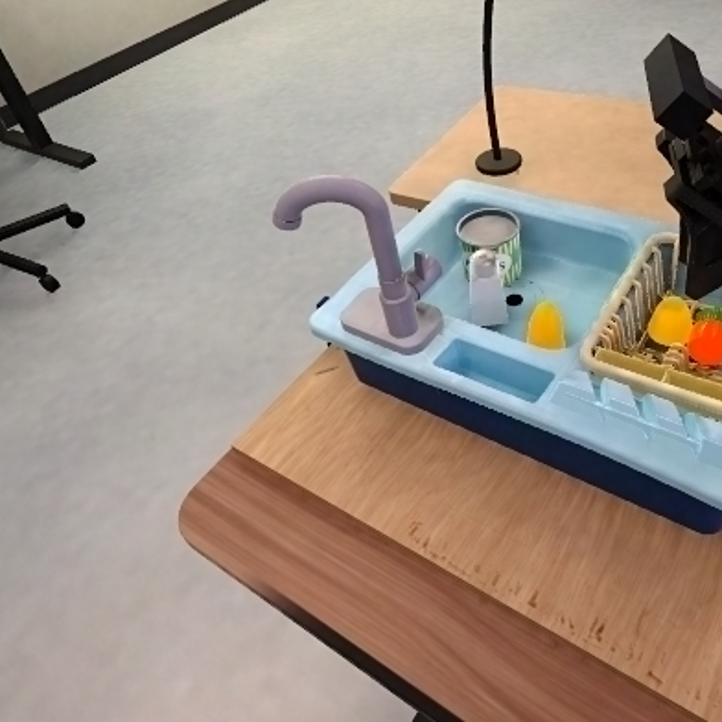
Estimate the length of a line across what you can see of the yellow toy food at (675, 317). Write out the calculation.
Real span ≈ 4.3 cm
Edge pixels: (662, 344), (684, 300)
Span in pixels = √((684 - 662)² + (344 - 300)²) = 49 px
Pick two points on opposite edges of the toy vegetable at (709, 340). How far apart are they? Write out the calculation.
Real span ≈ 5.0 cm
Edge pixels: (704, 364), (718, 307)
Span in pixels = √((718 - 704)² + (364 - 307)²) = 59 px
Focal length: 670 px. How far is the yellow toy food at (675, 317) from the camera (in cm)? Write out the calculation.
Distance from the camera = focal length × real span / span in pixels = 670 × 4.3 / 49 = 58.8 cm
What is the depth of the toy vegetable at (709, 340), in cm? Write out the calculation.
Distance from the camera = focal length × real span / span in pixels = 670 × 5.0 / 59 = 56.8 cm
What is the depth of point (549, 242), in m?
0.704
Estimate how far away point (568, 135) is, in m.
1.065
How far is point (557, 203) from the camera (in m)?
0.697
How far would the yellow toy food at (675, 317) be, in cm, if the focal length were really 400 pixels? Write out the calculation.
Distance from the camera = focal length × real span / span in pixels = 400 × 4.3 / 49 = 35.1 cm
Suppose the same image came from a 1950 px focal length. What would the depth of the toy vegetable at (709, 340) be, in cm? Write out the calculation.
Distance from the camera = focal length × real span / span in pixels = 1950 × 5.0 / 59 = 165.3 cm
